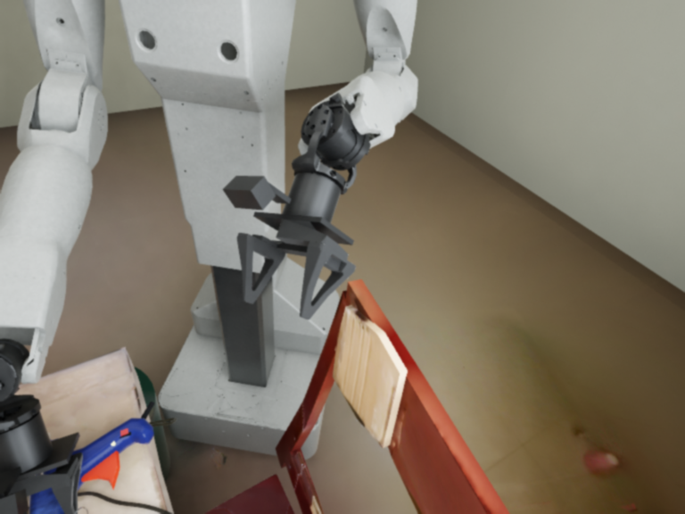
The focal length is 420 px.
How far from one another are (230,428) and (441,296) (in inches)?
46.01

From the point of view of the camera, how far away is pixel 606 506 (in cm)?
140.1

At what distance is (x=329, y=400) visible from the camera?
159.4 cm

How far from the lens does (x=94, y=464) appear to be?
0.583m

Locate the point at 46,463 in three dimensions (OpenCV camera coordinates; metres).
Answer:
(-0.349, 0.244, 0.500)

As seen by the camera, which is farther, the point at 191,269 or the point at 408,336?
the point at 191,269

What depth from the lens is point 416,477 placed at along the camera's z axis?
48.1cm

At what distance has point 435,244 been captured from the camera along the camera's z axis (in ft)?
7.667

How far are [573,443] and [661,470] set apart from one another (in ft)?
0.982

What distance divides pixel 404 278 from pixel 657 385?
1152 mm

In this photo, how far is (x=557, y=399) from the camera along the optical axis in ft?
5.526

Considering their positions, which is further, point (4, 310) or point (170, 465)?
point (170, 465)

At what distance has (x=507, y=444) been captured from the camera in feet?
5.011

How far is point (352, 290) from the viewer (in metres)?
0.545

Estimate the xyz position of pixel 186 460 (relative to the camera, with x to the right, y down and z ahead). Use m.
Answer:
(-0.511, 0.667, 1.392)

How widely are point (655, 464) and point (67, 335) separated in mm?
2276

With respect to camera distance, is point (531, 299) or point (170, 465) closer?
point (170, 465)
